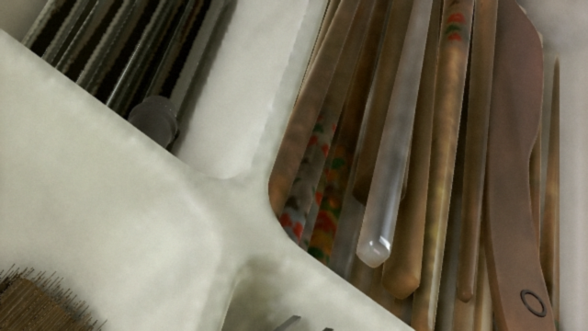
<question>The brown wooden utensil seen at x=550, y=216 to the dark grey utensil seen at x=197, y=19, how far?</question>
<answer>5.1 in</answer>
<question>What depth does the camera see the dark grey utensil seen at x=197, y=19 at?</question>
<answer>15.0 in</answer>
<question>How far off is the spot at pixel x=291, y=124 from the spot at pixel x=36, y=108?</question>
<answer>4.7 in</answer>
